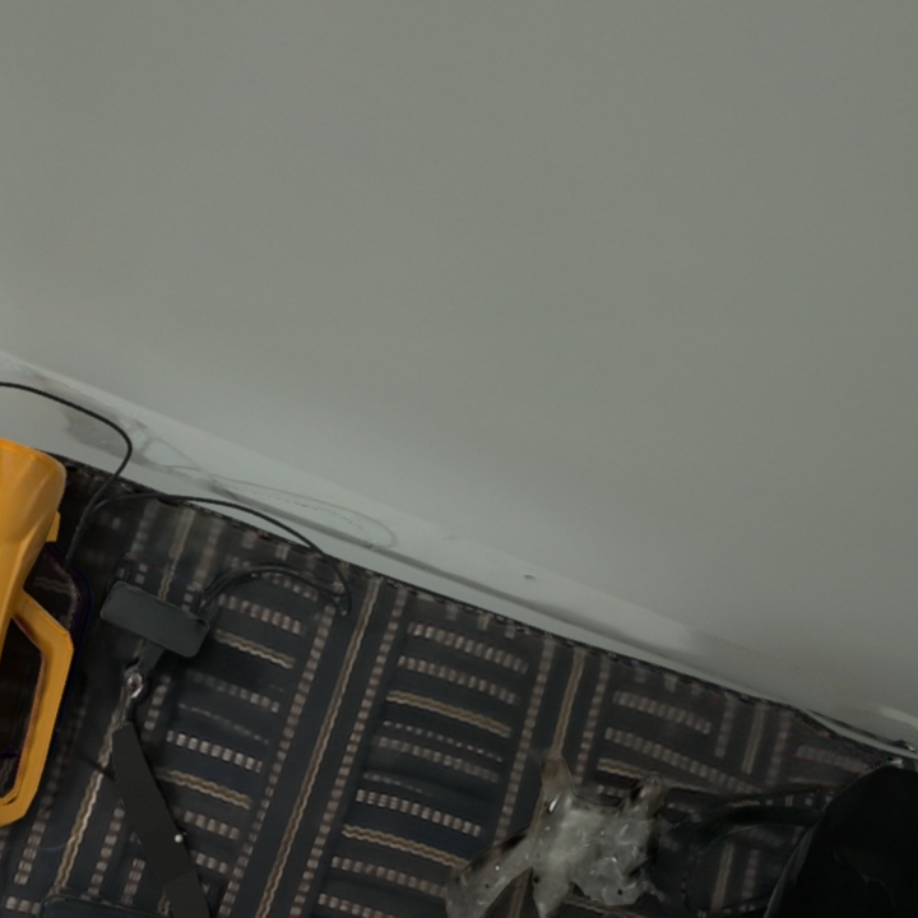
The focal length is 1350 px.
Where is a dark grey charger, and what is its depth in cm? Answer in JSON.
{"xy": [120, 606], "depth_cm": 86.7}
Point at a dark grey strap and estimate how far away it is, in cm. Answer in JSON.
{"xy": [145, 824], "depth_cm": 87.1}
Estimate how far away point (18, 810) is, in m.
0.818
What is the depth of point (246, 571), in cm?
91.4
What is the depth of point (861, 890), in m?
0.969
